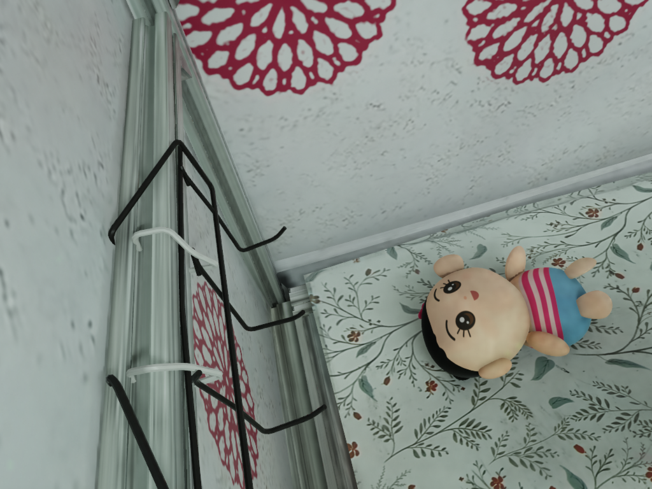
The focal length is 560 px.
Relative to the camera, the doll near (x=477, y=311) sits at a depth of 0.547 metres.
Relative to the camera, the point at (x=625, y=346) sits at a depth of 0.595 metres.
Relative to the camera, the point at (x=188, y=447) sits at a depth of 0.231 metres.
